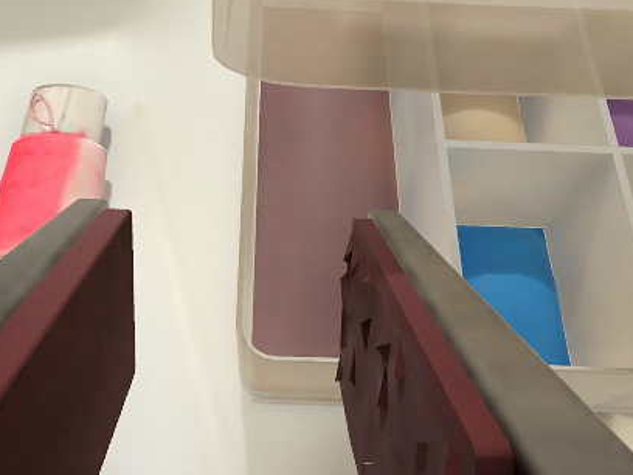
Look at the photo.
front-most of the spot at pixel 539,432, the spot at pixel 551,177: The spot at pixel 539,432
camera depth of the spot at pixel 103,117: 13.9 centimetres
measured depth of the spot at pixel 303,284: 12.3 centimetres
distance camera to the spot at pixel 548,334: 12.3 centimetres
